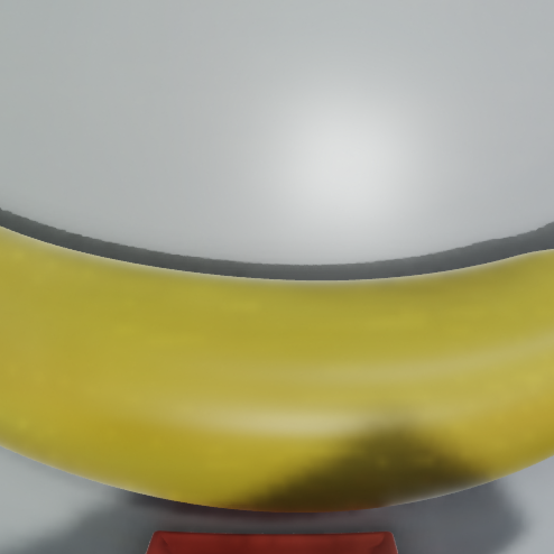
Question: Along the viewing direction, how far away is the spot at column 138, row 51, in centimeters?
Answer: Roughly 9.0 cm.

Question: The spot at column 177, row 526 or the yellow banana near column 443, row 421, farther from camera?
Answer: The spot at column 177, row 526, I'd say.

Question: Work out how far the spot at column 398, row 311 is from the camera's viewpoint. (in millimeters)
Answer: About 69 mm from the camera.

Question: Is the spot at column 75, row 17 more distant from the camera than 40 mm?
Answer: yes

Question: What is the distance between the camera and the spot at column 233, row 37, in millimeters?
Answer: Depth: 89 mm.

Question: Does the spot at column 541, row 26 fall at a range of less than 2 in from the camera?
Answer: no

